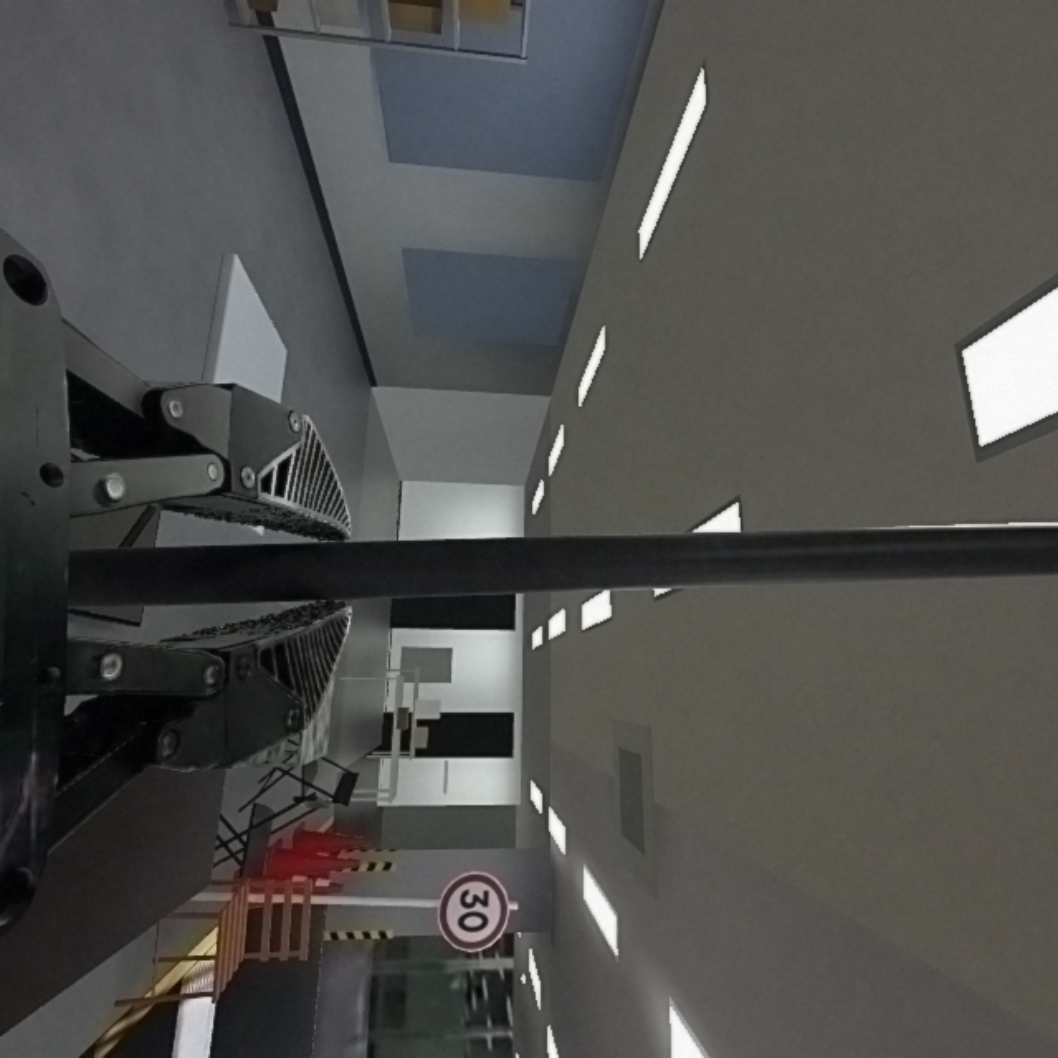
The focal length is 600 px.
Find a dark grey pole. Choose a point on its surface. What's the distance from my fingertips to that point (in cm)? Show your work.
Where the fingertips would meet: pixel (333, 570), depth: about 20.3 cm
Dark grey pole: pixel (800, 546), depth: about 18.9 cm
Forward = object depth - fingertip depth = 18.9 - 20.3 = -1.4 cm
Right of the fingertips: about 15.3 cm
Down from the fingertips: about -0.9 cm
Straight-line distance = sqrt(forward^2 + right^2 + down^2) = sqrt((-1.4)^2 + 15.3^2 + (-0.9)^2) = 15.4 cm
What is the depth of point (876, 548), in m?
0.19
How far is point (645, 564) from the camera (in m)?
0.18
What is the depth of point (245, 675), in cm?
12.9
